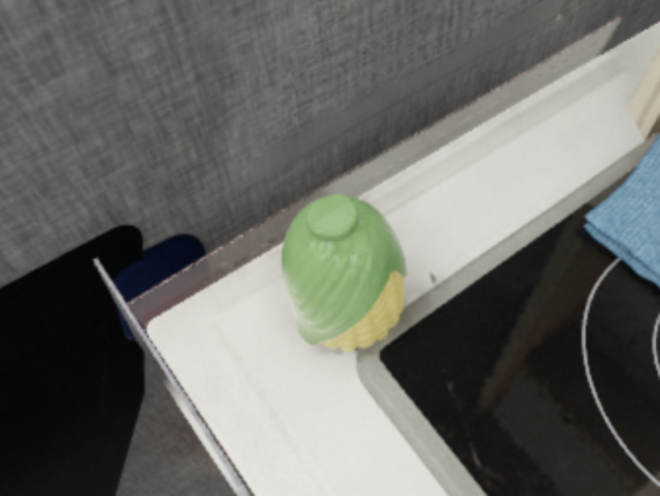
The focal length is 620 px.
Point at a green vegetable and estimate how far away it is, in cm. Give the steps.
Location: (357, 273)
Edge pixels: (285, 288), (403, 255)
Apparent size = √((403 - 285)² + (288 - 255)²) = 123 px
True size ≈ 3.6 cm
Depth = focal length · true size / apparent size = 620 · 3.6 / 123 = 18.1 cm
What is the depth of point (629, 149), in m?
0.25
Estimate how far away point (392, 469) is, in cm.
18.7
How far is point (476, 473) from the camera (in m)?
0.18
